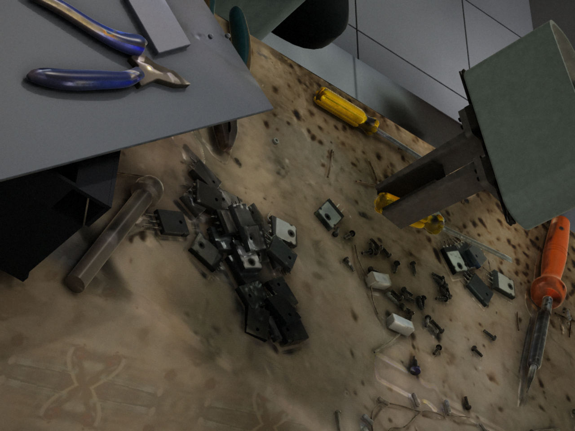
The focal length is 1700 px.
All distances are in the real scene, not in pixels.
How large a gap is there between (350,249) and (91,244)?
0.286 m

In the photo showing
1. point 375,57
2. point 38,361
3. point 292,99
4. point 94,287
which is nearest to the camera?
point 38,361

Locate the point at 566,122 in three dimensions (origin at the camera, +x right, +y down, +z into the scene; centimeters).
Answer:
(21.4, -7.1, 130.7)

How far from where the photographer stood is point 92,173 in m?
1.083

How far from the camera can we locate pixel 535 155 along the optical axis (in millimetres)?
1311

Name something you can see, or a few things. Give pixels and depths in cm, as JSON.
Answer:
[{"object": "orange soldering iron", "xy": [556, 253], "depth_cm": 161.1}, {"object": "yellow screwdriver", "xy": [437, 222], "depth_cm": 142.7}, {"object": "blue-handled cutters", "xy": [150, 74], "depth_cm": 113.4}, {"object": "dark grey transistor", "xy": [281, 255], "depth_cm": 134.4}]

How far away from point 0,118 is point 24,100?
0.091 feet

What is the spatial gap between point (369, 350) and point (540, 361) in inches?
8.05

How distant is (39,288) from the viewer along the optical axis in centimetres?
116.1

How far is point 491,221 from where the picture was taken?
160.8 centimetres

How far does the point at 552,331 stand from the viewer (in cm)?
158.0

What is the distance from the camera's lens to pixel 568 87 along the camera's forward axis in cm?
131.9

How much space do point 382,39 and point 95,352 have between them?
213.2cm

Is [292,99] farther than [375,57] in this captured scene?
No

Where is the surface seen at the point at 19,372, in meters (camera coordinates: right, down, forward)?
(-0.175, 0.102, 1.109)

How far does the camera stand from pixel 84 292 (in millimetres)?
1189

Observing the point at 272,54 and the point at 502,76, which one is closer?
the point at 502,76

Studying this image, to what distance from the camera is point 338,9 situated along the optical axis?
2.288 meters
